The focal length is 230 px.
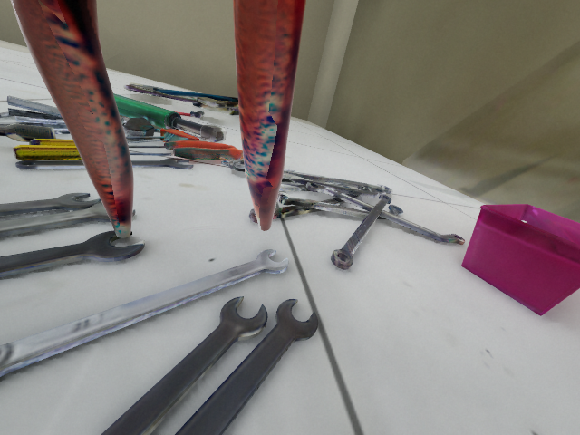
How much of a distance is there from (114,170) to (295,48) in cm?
11.4

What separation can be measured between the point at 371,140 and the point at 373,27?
729mm

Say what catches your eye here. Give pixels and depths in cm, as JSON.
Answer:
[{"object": "dark open-ended spanner", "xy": [147, 421], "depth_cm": 8.6}, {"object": "pink parts box", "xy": [523, 252], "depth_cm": 19.0}, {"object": "silver spanner", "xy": [78, 328], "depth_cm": 11.1}]

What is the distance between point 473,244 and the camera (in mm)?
227

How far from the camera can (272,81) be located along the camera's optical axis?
8.0 centimetres

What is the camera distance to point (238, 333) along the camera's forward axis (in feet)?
0.40

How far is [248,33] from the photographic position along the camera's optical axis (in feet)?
0.24

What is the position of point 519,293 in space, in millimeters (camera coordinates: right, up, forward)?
(217, -71, 197)

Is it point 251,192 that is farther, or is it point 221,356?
point 251,192

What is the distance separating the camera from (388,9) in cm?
121.8

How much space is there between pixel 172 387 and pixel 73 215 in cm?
15.5

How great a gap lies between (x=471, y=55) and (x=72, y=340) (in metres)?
1.07

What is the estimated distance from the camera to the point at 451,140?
2.409 feet

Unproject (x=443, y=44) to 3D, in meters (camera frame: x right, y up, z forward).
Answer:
(0.580, 0.643, 0.814)

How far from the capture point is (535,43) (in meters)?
0.53

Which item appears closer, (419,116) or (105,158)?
(105,158)

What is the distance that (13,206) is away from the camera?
0.596 ft

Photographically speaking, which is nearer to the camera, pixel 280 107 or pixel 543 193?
pixel 280 107
